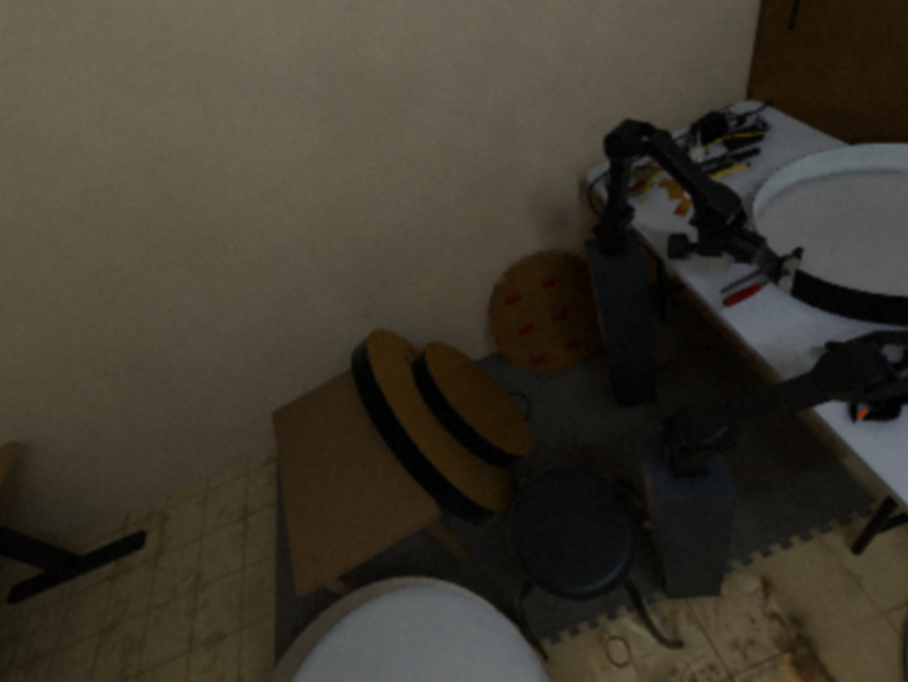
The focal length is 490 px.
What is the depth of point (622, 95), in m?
1.581
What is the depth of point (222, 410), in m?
2.033
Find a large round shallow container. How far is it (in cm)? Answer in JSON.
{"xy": [851, 225], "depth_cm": 118.7}
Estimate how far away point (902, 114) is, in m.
1.257
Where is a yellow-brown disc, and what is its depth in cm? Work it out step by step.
Location: (460, 391)
Opposite edges: (418, 352), (524, 458)
Size in pixels = √((524 - 418)² + (458 - 352)²) = 150 px
Real size ≈ 49.7 cm
Depth = focal length × real size / size in pixels = 490 × 49.7 / 150 = 162.4 cm
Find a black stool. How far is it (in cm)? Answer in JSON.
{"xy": [581, 539], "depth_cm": 116.9}
